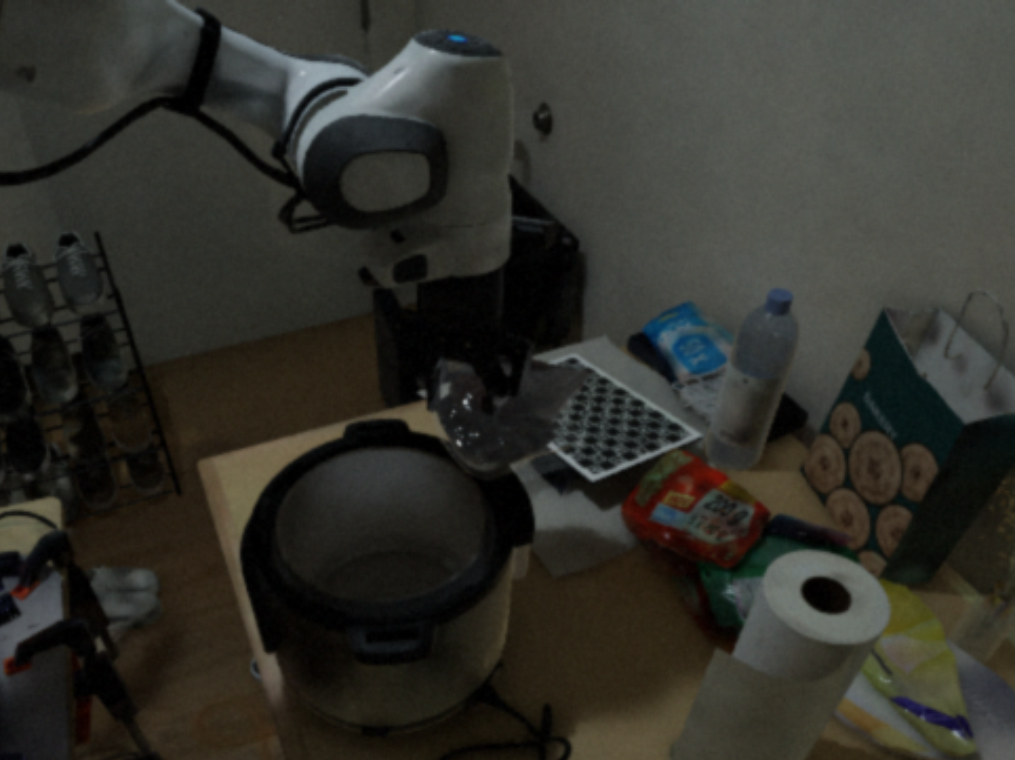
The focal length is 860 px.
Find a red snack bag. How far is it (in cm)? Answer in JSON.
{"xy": [725, 516], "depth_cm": 110.2}
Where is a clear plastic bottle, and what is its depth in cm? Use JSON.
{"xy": [735, 432], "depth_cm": 120.3}
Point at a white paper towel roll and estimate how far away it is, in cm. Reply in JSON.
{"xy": [839, 605], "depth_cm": 75.9}
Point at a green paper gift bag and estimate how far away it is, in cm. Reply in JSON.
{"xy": [959, 434], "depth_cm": 91.7}
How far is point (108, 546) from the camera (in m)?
2.23
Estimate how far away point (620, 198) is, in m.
1.66
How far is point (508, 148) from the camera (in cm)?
68.6
